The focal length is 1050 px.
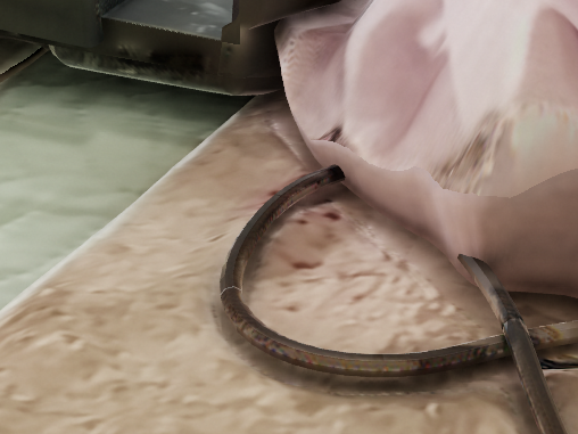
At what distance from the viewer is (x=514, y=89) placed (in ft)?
0.680

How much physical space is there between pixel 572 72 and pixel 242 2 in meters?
0.109

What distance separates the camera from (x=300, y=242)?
24.1 cm

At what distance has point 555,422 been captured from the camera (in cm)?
18.2

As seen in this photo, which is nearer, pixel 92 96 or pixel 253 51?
pixel 253 51

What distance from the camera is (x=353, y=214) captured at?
0.254 meters

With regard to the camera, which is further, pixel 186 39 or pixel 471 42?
pixel 186 39

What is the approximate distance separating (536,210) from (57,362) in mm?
98

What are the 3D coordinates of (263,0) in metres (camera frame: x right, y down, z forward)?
(-0.007, -0.059, 0.285)

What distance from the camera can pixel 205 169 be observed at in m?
0.272

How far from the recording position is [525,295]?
229 millimetres

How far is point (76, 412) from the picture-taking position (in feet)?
0.612

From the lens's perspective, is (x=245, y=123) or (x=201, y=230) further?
(x=245, y=123)

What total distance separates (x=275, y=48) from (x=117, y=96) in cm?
5.2

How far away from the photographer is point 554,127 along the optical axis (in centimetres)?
20.2

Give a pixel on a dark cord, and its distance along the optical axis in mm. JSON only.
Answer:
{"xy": [322, 175], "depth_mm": 259}

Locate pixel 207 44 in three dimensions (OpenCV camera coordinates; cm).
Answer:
(-2.3, -4.8, 29.6)

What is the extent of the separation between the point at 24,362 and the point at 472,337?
8.7cm
